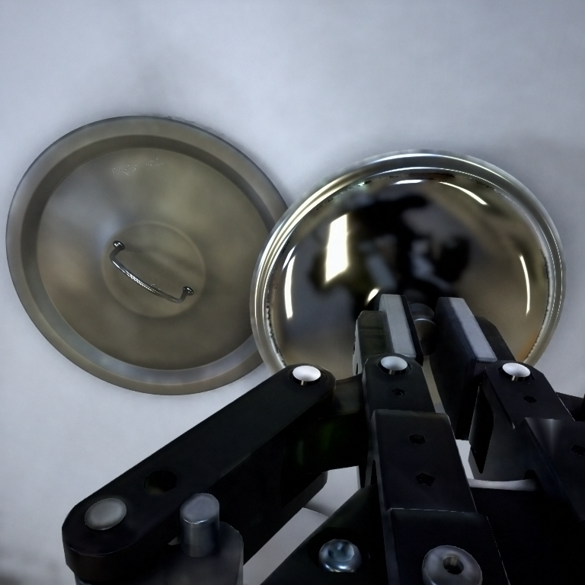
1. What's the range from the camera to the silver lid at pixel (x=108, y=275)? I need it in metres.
Approx. 0.20m.
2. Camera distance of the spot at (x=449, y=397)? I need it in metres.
Approx. 0.14m.
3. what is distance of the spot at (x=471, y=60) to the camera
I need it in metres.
Approx. 0.17m.
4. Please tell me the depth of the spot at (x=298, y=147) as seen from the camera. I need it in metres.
Approx. 0.18m.
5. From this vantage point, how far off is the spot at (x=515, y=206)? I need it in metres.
Approx. 0.16m.
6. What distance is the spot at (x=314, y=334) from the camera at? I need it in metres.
Approx. 0.17m.
